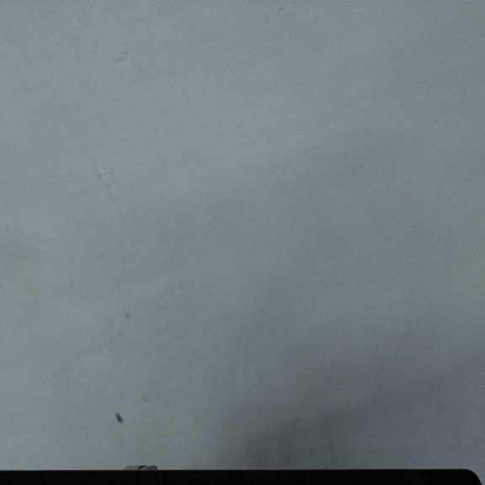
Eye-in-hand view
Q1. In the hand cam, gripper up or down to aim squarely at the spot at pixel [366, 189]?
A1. up

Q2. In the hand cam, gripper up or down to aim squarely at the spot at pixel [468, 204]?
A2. up

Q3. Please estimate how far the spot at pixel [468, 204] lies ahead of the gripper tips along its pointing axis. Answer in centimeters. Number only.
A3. 10

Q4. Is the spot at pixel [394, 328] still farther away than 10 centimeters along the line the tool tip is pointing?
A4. no

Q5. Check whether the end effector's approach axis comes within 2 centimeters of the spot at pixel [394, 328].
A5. no

